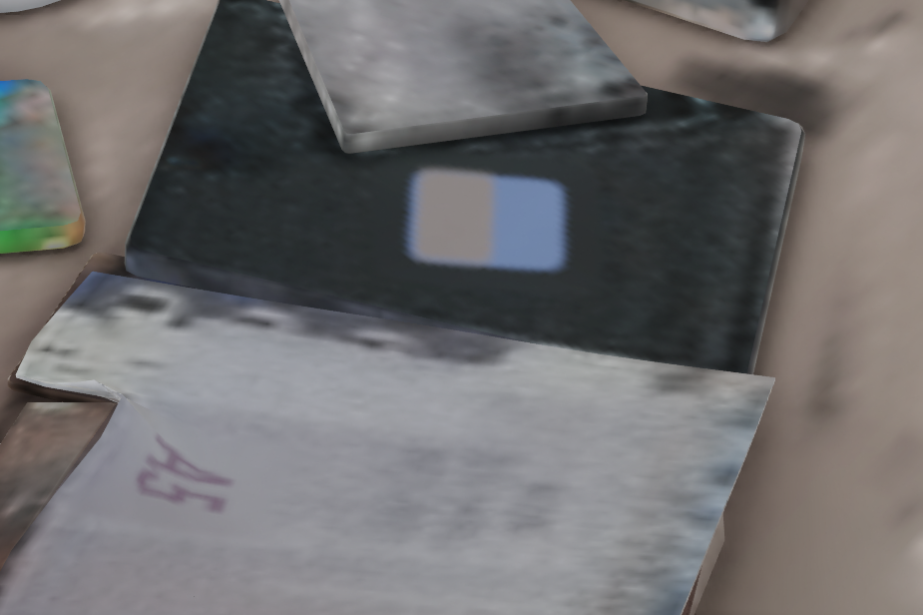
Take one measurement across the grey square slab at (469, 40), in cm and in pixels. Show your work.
Actual size ≈ 9.2 cm
Edge pixels: (305, 62), (590, 24)
Apparent size = √((590 − 305)² + (62 − 24)²) = 288 px
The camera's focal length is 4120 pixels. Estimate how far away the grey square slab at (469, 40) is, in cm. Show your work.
Distance = focal length × actual size / apparent size = 4120 × 9.2 / 288 = 131.6 cm
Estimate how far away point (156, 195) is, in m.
1.191
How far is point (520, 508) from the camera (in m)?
1.049
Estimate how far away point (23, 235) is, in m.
1.177
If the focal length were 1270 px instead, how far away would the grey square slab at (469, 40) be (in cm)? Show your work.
Distance = focal length × actual size / apparent size = 1270 × 9.2 / 288 = 40.6 cm
